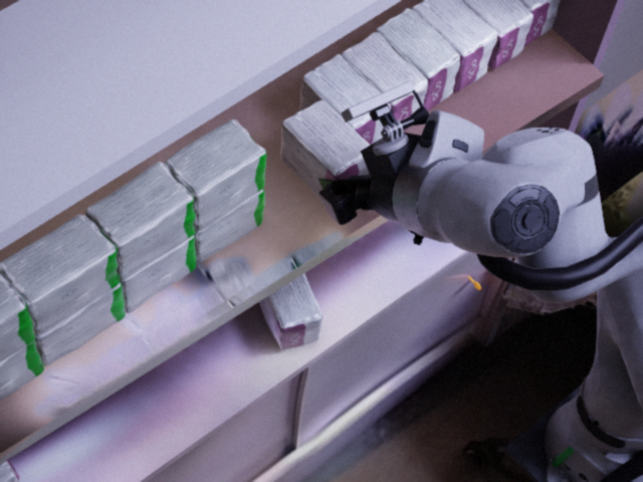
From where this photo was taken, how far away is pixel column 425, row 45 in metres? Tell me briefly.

Around 1.60 metres.

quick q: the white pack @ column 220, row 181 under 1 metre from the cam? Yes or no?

No.

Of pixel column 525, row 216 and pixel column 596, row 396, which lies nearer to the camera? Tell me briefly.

Pixel column 525, row 216 is closer to the camera.

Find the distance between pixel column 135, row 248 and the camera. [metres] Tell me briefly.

Its depth is about 1.37 metres.

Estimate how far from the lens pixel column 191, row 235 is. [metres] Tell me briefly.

Approximately 1.44 metres.

